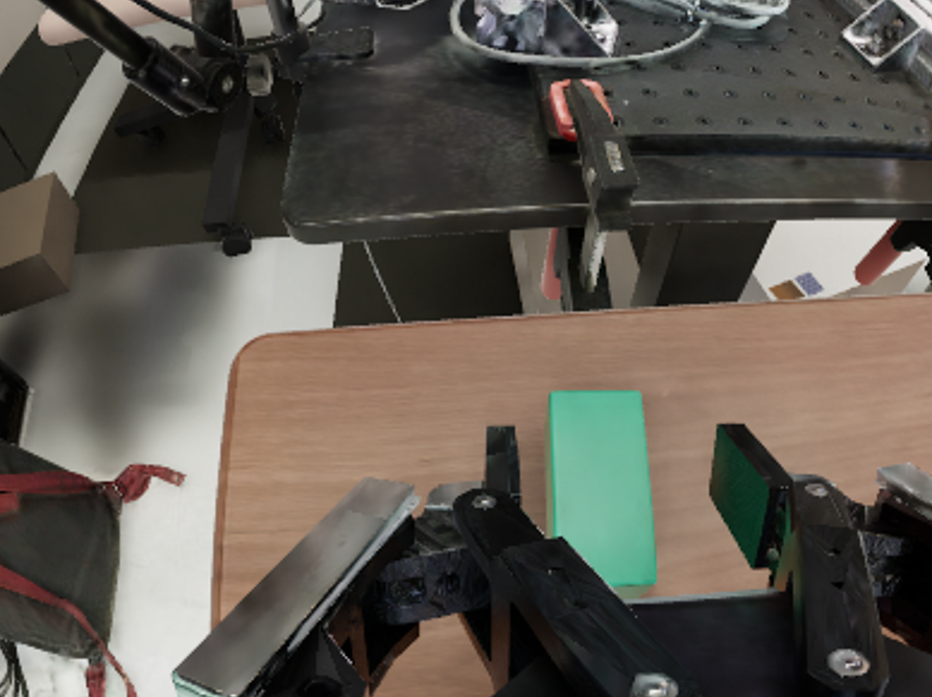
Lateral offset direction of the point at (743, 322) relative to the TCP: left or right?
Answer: right
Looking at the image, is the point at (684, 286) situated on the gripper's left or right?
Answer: right
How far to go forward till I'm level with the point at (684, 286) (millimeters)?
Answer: 378
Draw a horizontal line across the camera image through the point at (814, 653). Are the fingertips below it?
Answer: no
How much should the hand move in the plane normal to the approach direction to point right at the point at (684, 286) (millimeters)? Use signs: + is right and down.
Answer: 126, 25
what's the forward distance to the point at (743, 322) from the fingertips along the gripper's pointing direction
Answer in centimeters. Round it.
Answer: 8
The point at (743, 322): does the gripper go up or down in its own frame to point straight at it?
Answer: up
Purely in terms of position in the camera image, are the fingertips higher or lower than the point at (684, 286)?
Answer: lower
